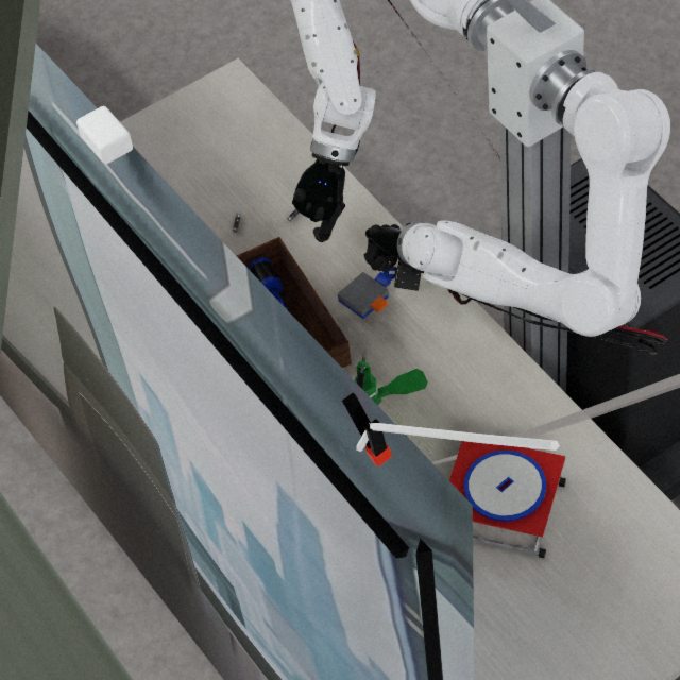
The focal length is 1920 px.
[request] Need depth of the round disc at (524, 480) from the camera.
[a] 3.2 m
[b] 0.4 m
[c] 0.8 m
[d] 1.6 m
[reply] a
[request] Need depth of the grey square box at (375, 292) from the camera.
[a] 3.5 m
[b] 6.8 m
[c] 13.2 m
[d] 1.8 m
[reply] a
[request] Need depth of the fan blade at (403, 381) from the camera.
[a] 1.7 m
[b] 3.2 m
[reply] b
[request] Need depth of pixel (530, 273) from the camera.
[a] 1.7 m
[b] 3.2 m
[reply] b
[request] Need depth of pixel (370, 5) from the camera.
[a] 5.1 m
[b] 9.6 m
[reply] a
